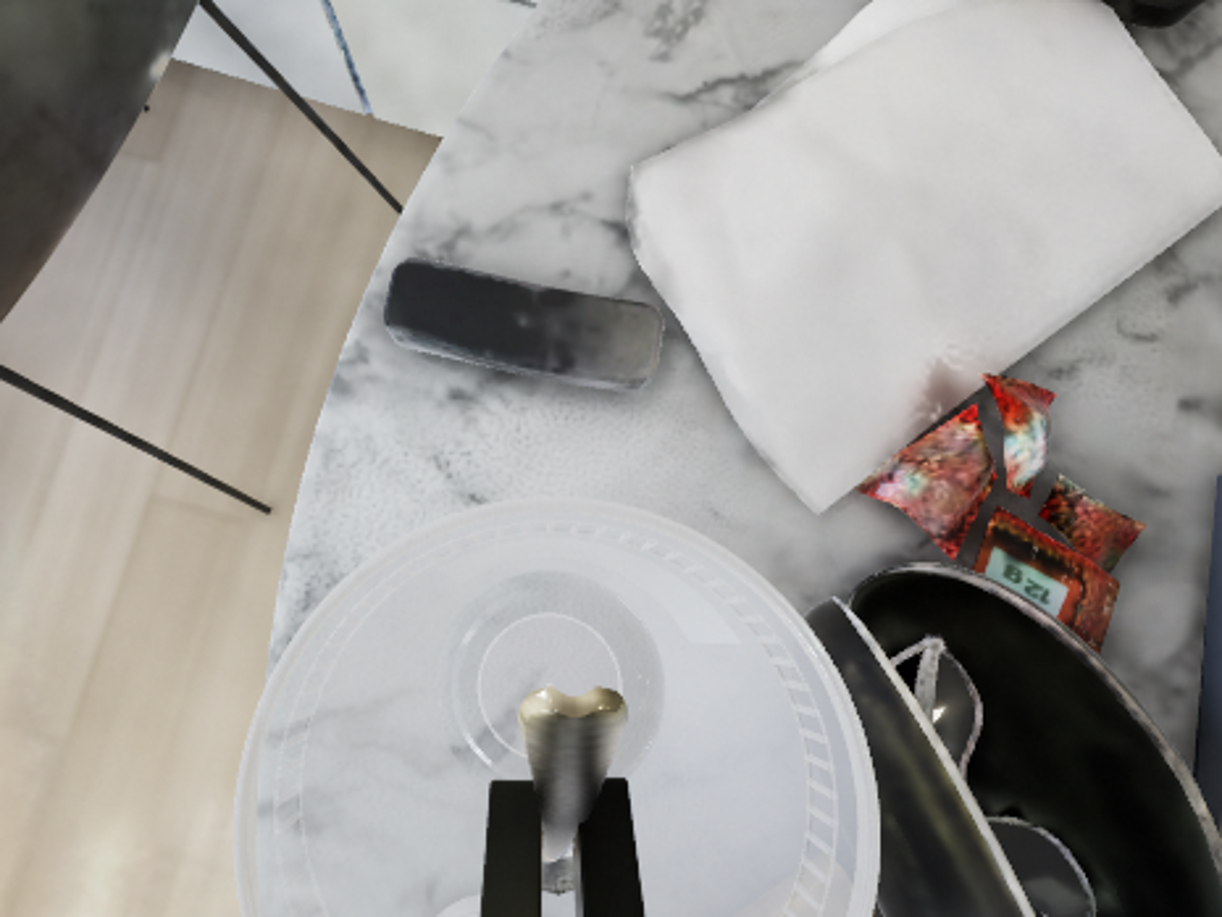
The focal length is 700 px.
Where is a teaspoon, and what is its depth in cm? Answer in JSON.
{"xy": [576, 731], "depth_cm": 5.0}
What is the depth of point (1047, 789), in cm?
25.0
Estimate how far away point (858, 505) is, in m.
0.274
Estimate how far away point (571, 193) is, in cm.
29.0
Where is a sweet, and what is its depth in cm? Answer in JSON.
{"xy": [1110, 537], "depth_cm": 26.0}
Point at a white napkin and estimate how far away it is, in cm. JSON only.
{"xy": [815, 292], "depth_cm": 27.8}
